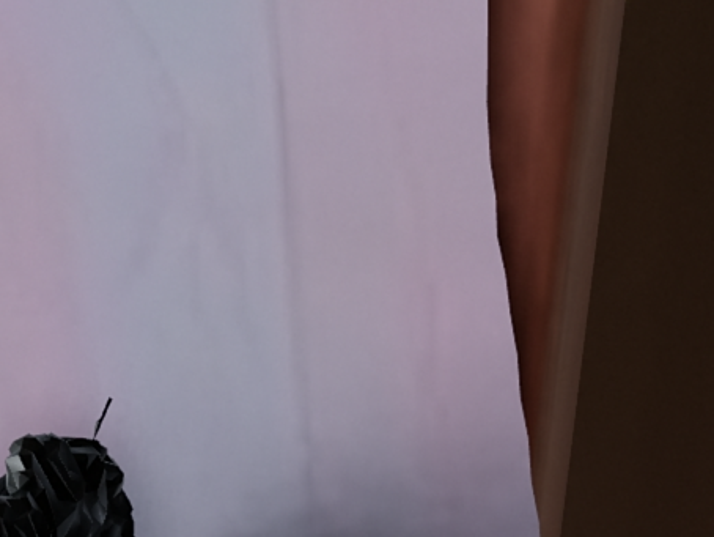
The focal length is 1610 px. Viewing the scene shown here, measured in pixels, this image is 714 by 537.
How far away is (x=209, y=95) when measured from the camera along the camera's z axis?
4.37 inches

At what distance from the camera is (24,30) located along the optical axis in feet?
0.38

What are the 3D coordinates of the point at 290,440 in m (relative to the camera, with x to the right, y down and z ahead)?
(-0.004, 0.012, 0.110)

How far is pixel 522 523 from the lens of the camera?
0.11 m

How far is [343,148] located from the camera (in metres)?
0.11

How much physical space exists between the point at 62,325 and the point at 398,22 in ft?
0.10

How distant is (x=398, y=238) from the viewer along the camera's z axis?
108mm

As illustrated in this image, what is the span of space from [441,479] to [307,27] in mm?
31

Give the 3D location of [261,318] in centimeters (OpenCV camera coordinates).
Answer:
(-0.6, 0.3, 11.0)

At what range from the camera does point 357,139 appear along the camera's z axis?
10.8cm

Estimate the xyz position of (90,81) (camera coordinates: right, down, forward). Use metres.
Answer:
(-0.018, -0.013, 0.113)

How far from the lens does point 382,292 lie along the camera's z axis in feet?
0.35

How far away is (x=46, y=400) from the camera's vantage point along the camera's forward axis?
0.378ft

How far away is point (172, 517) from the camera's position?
113 mm
